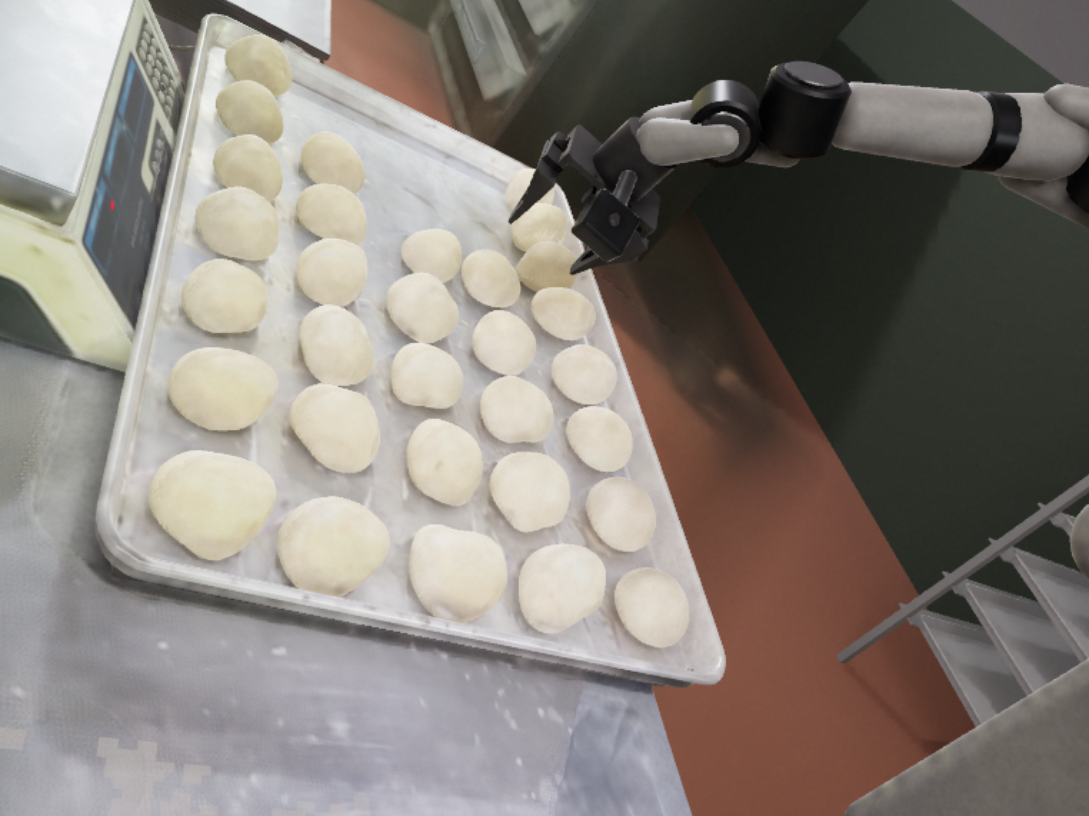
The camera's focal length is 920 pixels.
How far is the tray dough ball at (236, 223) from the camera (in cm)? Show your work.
Physical size ≈ 6.3 cm
Opposite edges: (195, 223), (278, 223)
Apparent size = 278 - 195 = 83 px
Depth = focal length × physical size / apparent size = 920 × 6.3 / 83 = 69.8 cm
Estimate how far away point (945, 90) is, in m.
0.740
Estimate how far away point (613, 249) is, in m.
0.719
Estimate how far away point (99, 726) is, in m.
0.458
